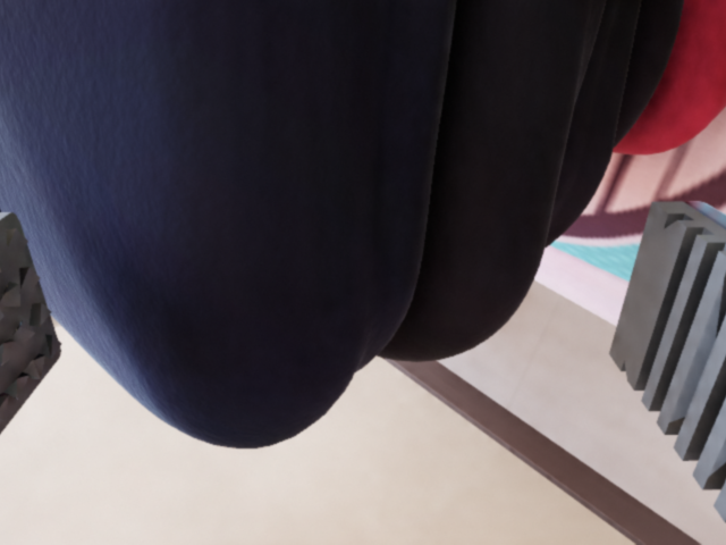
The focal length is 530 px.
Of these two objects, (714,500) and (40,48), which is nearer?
(40,48)

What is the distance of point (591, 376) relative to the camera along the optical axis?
85.3 cm

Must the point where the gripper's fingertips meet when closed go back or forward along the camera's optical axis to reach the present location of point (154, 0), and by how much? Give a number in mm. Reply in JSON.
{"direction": "back", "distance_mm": 20}

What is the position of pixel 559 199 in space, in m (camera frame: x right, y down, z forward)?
(0.045, -0.017, 0.122)

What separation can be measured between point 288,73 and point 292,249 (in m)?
0.020

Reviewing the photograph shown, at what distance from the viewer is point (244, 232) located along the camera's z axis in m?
0.062

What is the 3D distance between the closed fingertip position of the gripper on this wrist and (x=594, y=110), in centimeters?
7.7

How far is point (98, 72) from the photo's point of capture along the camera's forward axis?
2.36 inches

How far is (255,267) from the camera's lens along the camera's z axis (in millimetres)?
64

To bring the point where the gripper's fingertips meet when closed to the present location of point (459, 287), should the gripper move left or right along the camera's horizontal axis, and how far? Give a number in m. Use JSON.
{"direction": "right", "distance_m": 0.020}

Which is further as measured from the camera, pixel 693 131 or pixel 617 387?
pixel 617 387

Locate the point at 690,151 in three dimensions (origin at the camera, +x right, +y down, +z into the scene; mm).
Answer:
(119, -44, 193)

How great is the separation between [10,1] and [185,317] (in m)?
0.045

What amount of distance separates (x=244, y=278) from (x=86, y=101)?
0.028m

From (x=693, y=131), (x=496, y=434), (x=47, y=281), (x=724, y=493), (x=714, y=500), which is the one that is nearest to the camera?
(x=724, y=493)

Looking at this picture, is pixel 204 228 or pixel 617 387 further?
pixel 617 387

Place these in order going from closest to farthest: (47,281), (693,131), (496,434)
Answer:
(47,281) → (693,131) → (496,434)

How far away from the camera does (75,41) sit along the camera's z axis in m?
0.061

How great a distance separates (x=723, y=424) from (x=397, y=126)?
0.049 meters

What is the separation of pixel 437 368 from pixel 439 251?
3.261 ft

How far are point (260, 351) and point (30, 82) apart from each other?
0.151 feet

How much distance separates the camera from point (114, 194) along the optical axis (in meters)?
0.065

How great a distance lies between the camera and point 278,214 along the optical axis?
6.2 cm

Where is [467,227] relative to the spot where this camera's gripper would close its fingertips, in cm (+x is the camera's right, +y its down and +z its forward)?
(2.0, -0.9, 1.5)

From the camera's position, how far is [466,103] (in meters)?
0.079

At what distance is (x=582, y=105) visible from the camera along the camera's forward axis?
4.35 inches

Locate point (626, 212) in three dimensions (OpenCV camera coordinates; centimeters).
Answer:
(10.7, -2.4, 21.6)
